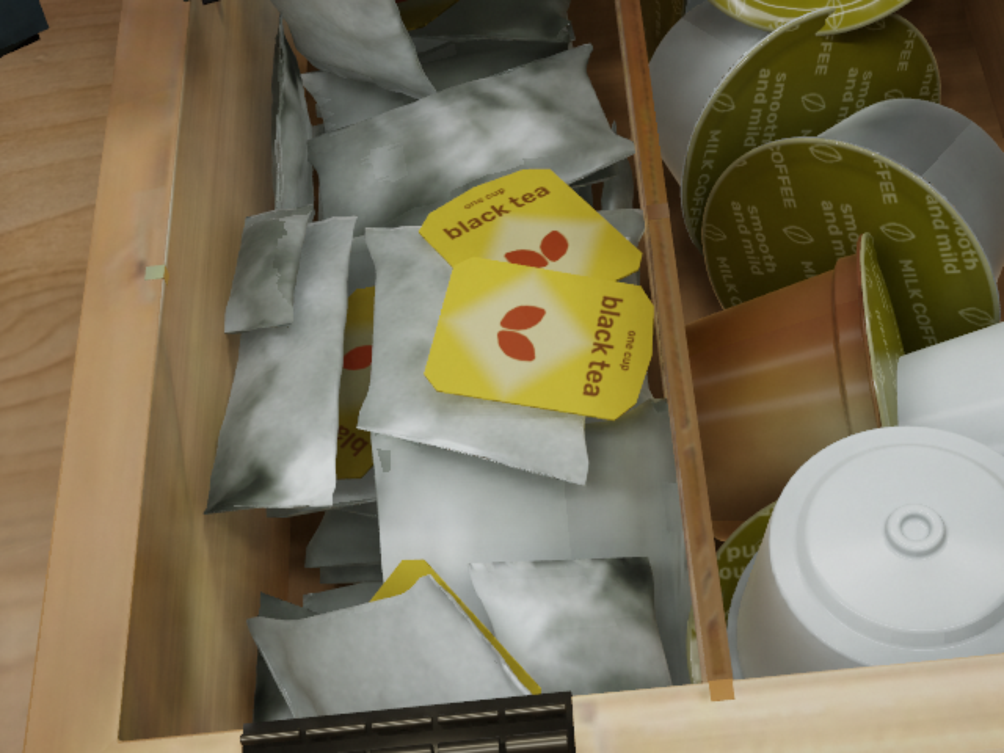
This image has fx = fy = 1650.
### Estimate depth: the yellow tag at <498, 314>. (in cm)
Approximately 24.2 centimeters

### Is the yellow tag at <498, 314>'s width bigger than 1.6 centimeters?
Yes

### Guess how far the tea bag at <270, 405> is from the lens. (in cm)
Approximately 23.9 centimeters

